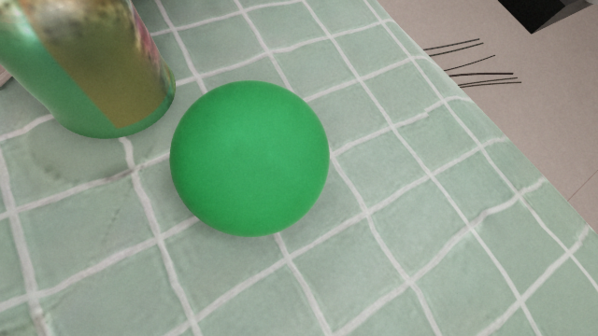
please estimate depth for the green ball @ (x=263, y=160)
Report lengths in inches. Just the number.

3.1

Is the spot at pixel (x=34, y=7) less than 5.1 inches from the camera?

yes

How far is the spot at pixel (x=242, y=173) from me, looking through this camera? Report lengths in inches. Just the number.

3.1

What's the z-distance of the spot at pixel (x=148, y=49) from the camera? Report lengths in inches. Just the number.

4.5

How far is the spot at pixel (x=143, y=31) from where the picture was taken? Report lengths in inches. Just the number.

4.3

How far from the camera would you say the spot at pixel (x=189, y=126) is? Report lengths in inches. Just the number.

3.3

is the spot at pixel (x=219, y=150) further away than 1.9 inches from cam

yes

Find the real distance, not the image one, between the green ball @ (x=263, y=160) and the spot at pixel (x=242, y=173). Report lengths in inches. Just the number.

0.3

